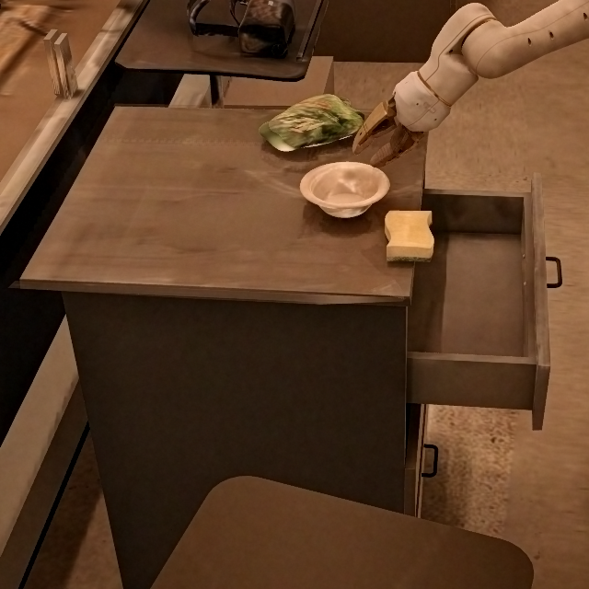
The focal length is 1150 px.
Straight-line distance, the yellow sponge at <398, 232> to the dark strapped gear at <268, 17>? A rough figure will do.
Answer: Approx. 0.9 m.
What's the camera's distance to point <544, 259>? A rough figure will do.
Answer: Approx. 2.0 m.
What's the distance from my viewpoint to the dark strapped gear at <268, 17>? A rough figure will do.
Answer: Approx. 2.5 m.
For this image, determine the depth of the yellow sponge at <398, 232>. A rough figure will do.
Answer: Approx. 1.8 m.
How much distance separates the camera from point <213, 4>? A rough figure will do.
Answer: Approx. 2.8 m.
